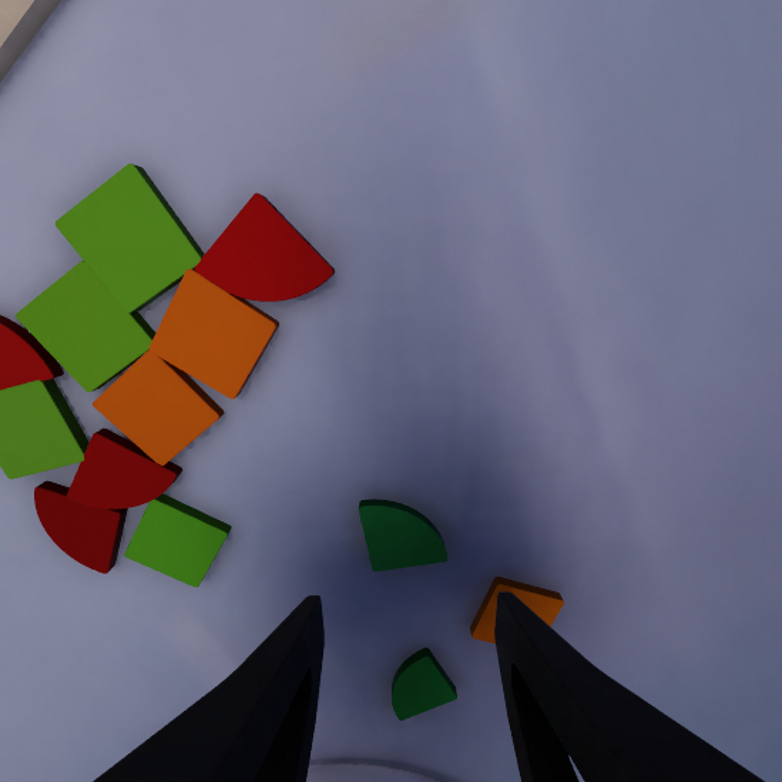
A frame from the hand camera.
**Question:** Work out how far the gripper fingertips are from the surface at [168, 465].
**Answer:** approximately 0.087 metres

**Question:** left or right of the jaws: the surface at [138, 190]
**Answer:** left

**Question:** Give the fingertip-relative position of the surface at [90, 332], gripper frame.
**Answer:** left 0.086 metres, up 0.060 metres, forward 0.041 metres

